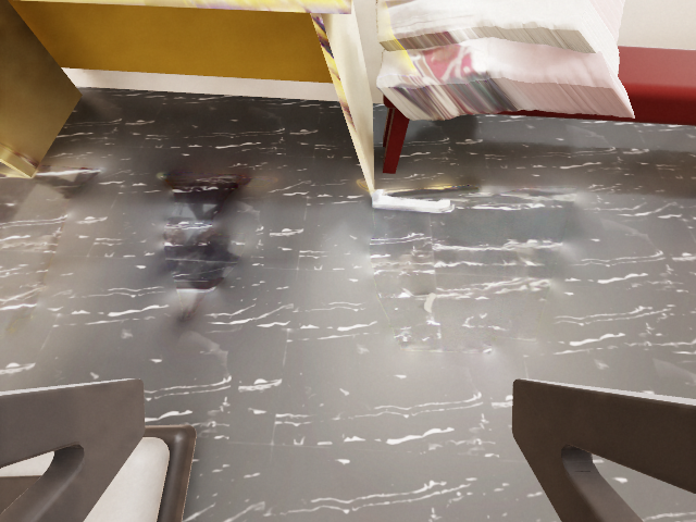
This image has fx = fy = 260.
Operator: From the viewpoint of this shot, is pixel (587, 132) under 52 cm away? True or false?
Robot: false
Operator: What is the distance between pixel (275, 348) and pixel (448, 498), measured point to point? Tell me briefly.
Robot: The actual distance between pixel (275, 348) and pixel (448, 498) is close to 50.7 cm.
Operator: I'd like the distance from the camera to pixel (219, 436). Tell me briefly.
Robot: The range from the camera to pixel (219, 436) is 59.9 cm.
